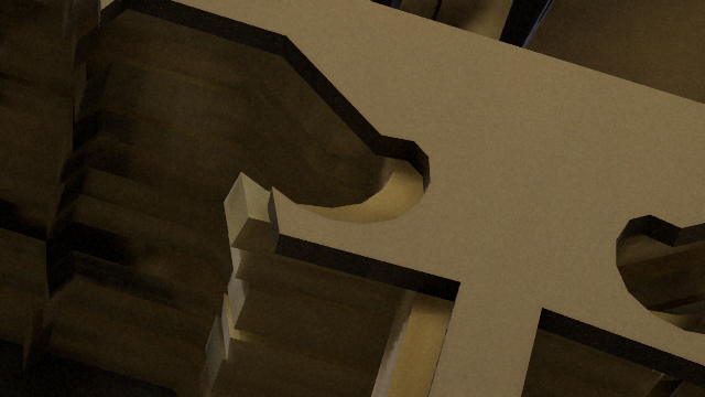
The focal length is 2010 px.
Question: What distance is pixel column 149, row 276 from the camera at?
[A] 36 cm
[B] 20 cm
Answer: A

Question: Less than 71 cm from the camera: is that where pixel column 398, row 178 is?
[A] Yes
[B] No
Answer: A

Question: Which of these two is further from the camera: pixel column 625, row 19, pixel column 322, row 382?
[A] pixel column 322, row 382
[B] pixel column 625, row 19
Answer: B

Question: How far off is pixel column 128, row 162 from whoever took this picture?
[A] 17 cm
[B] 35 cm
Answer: B

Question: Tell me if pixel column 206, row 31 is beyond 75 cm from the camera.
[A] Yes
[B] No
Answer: B

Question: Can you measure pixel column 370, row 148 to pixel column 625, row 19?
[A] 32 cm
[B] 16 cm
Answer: B

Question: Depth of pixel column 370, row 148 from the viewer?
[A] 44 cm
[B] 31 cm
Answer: B

